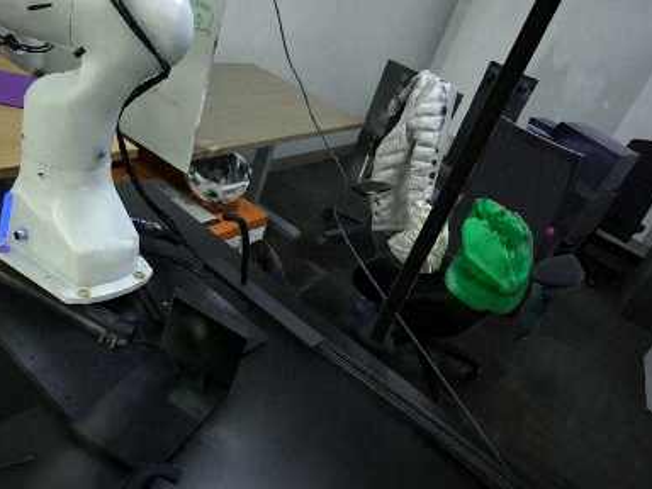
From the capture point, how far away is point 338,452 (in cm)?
68.6

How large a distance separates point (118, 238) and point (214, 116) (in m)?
1.327

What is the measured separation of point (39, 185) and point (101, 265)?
0.416ft

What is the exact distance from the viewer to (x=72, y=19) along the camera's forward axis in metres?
0.580

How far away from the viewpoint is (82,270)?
0.679m

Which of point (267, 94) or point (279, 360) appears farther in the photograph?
point (267, 94)

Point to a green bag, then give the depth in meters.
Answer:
(479, 269), 1.891 meters

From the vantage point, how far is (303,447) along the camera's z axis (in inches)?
26.52

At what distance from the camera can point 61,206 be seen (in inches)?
26.60

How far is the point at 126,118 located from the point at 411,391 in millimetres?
1303

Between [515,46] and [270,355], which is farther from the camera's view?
[270,355]

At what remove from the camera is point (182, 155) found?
5.256 feet

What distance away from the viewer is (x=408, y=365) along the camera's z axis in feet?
7.539

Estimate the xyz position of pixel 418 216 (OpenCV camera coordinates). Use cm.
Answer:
(34.2, -10.3, 198.6)

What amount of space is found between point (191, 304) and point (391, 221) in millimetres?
1909

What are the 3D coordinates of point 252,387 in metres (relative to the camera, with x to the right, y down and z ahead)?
(-0.101, 0.197, 0.728)

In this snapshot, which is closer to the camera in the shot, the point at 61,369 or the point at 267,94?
the point at 61,369

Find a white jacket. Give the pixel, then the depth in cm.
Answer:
(411,170), 227.9 cm

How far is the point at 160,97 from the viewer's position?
158.0 centimetres

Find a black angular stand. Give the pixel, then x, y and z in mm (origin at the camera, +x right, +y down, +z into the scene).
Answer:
(170, 415), at (-184, 203, 628)
